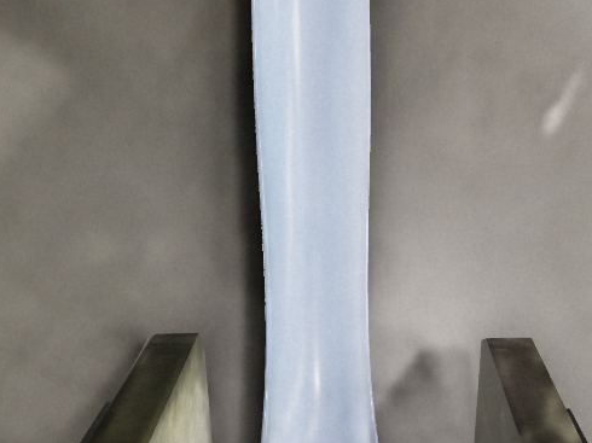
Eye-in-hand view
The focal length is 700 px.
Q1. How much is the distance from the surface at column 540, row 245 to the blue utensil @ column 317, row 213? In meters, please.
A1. 0.035 m.

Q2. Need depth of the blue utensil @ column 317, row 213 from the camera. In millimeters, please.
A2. 99 mm.

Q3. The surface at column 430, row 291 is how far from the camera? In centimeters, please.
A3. 10.5 cm.

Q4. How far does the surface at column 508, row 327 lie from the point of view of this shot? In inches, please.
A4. 4.1 in.

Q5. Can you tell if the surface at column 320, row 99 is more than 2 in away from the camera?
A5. Yes.

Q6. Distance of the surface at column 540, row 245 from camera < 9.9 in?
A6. Yes.

